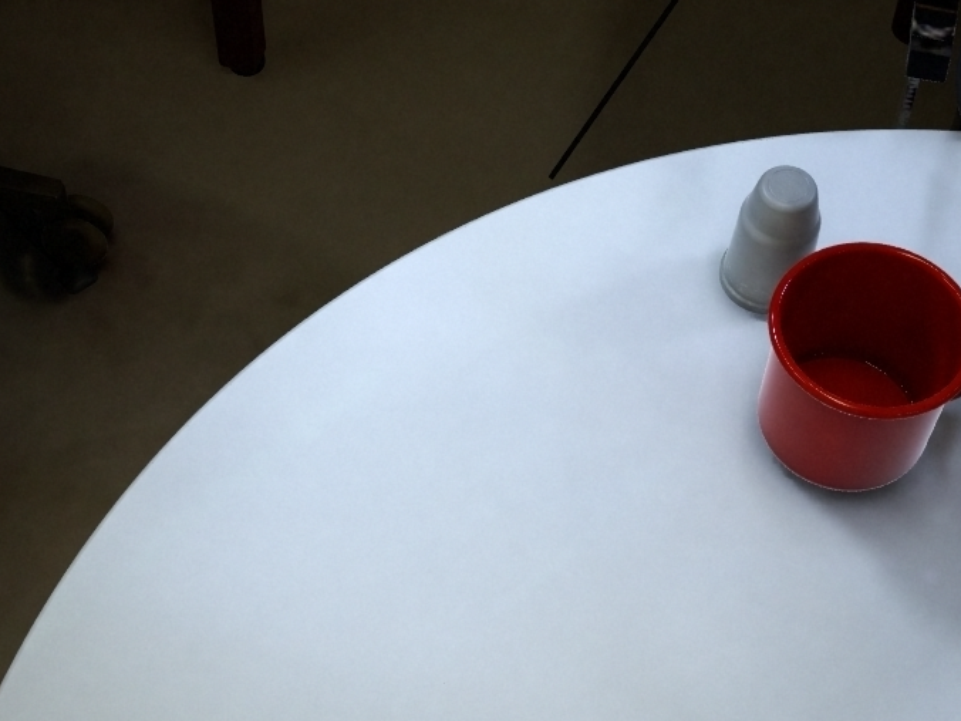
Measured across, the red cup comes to 0.11 m.
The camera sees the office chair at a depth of 1.77 m.
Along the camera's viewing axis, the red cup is 0.89 m out.
